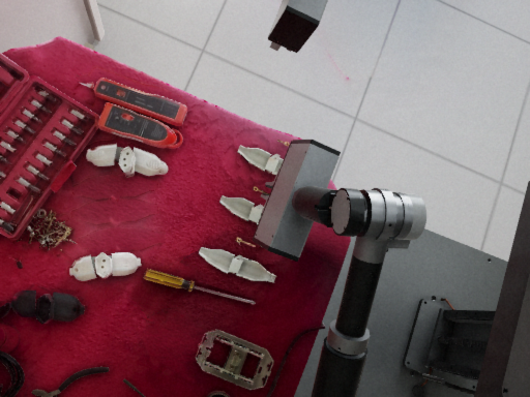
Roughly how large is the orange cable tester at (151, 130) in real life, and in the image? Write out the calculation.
Actual size ≈ 13.3 cm
Opposite edges: (100, 114), (182, 141)
Size in pixels = √((182 − 100)² + (141 − 114)²) = 86 px
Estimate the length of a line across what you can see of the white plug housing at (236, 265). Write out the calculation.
Actual size ≈ 12.7 cm
Opposite edges: (198, 253), (275, 277)
Size in pixels = √((275 − 198)² + (277 − 253)²) = 81 px
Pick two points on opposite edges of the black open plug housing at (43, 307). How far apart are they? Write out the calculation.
Actual size ≈ 10.4 cm
Opposite edges: (11, 306), (84, 309)
Size in pixels = √((84 − 11)² + (309 − 306)²) = 73 px
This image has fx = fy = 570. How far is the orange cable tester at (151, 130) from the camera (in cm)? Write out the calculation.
Distance from the camera = focal length × actual size / size in pixels = 570 × 13.3 / 86 = 88.2 cm
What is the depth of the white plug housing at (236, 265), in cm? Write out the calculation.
Distance from the camera = focal length × actual size / size in pixels = 570 × 12.7 / 81 = 89.4 cm
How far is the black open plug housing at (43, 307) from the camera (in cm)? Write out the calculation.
Distance from the camera = focal length × actual size / size in pixels = 570 × 10.4 / 73 = 81.2 cm
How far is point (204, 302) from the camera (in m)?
0.89
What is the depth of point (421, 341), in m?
1.35
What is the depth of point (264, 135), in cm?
95.1
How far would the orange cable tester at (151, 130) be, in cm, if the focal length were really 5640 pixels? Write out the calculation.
Distance from the camera = focal length × actual size / size in pixels = 5640 × 13.3 / 86 = 872.2 cm
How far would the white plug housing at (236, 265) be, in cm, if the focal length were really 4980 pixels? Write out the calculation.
Distance from the camera = focal length × actual size / size in pixels = 4980 × 12.7 / 81 = 780.8 cm
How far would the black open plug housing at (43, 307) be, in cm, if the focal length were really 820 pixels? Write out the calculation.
Distance from the camera = focal length × actual size / size in pixels = 820 × 10.4 / 73 = 116.8 cm
